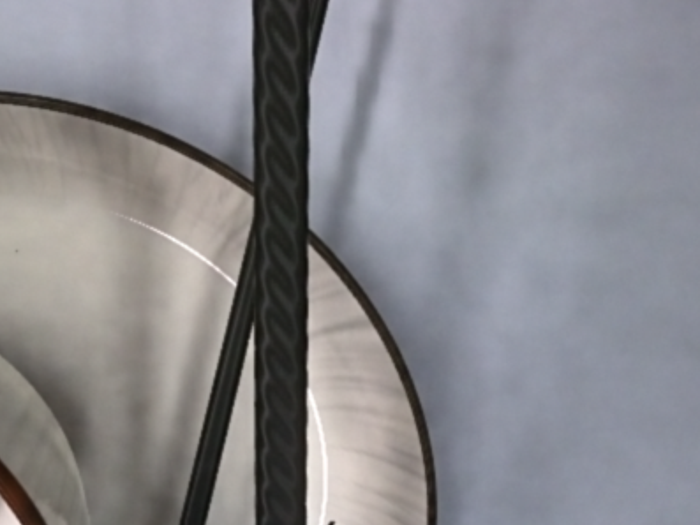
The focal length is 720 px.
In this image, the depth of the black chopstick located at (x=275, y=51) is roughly 7.0 cm.
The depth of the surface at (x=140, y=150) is 13.8 cm.
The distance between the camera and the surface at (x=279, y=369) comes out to 7.6 cm.
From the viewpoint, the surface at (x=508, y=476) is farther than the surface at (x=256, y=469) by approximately 10.9 cm.
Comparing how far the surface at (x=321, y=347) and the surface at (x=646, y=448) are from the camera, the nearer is the surface at (x=321, y=347).
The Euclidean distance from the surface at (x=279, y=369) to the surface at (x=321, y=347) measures 8.7 cm.
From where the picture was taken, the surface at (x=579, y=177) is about 17.2 cm away.
